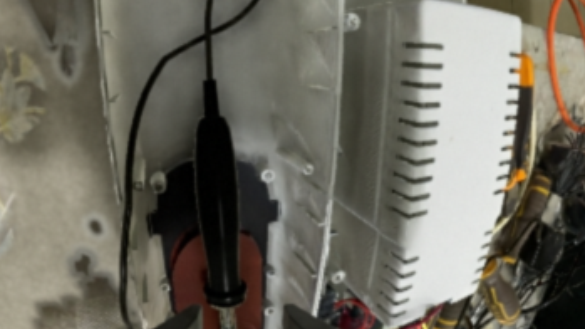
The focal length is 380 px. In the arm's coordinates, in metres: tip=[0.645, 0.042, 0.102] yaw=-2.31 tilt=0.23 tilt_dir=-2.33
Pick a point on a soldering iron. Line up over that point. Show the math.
Soldering iron: pixel (222, 167)
Going straight down, the gripper lands at: (212, 239)
Gap right in the image ≈ 0.006 m
Gap up in the image ≈ 0.041 m
Image right, in the arm's axes = (cos(yaw), sin(yaw)) = (cos(-2.31), sin(-2.31)) = (-0.674, -0.739)
Image up, in the arm's axes = (-sin(yaw), cos(yaw)) = (0.739, -0.674)
Move = gap right × image right + gap up × image up = 0.006 × (-0.674, -0.739) + 0.041 × (0.739, -0.674) = (0.026, -0.032) m
Goal = tip + move = (0.645, 0.042) + (0.026, -0.032) = (0.671, 0.010) m
Length of the move = √(0.026² + (-0.032)²) = 0.041 m
Lined up to begin with (within 0.02 m)? 0.041 ≥ 0.02, so no
